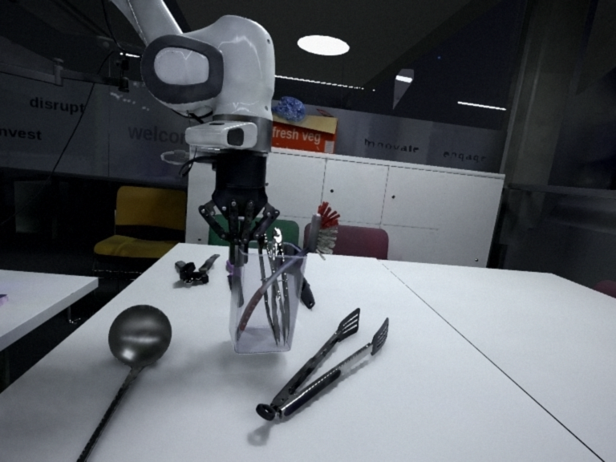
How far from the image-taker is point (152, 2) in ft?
1.726

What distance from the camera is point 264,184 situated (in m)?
0.521

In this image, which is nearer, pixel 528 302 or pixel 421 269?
pixel 528 302

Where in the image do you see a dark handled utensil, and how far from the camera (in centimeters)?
[200, 276], 86.9 centimeters

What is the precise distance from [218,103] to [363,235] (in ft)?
4.817

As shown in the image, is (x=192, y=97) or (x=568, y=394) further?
(x=568, y=394)

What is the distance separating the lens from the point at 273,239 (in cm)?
60.5

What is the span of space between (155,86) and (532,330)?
3.028 ft

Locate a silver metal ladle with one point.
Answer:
(134, 346)

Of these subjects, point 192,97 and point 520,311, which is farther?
point 520,311

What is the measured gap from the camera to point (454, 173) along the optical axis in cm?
218.0

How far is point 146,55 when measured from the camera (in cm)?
44.6

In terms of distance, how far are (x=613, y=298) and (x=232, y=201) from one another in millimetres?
1336

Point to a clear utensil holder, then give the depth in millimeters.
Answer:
(270, 321), 538 millimeters

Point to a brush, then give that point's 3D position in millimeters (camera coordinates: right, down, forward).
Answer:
[316, 224], at (13, -9, 527)

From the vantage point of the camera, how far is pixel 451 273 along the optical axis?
4.068 ft

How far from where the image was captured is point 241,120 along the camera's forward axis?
0.469m

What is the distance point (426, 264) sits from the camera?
134.2cm

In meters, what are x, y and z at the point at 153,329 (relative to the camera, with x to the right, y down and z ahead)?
(-0.249, 0.158, 0.551)

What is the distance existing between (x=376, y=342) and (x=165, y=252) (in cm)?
165.6

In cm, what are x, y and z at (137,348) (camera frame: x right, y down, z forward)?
(-26.8, 18.5, 53.8)
